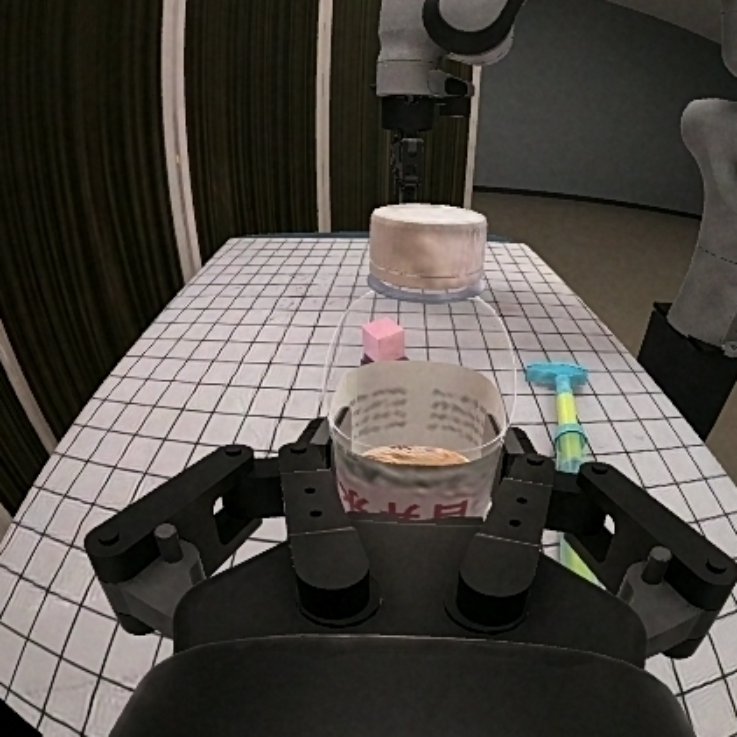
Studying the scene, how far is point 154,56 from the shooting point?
602mm

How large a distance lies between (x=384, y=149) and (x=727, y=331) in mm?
1063

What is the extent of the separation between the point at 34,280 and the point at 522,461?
100.0cm

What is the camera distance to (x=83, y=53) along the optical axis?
517 millimetres

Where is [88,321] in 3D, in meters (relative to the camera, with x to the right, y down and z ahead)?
(-0.654, -0.094, 0.810)

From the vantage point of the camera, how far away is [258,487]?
0.366 feet

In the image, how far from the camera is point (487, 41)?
1.051ft

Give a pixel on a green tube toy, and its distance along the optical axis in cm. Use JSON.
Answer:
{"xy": [569, 449], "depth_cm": 32.1}

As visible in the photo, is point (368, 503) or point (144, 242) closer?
point (368, 503)

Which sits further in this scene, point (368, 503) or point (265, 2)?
point (265, 2)

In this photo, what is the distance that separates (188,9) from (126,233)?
0.51 metres

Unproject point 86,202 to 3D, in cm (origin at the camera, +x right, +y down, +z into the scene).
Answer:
(-60.7, -32.8, 68.8)

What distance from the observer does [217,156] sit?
0.84 m

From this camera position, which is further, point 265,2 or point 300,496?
point 265,2

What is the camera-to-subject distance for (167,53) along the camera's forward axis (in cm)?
60.8

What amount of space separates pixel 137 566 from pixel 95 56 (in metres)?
0.94

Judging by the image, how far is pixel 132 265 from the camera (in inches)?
32.05

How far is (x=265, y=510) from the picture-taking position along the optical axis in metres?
0.11
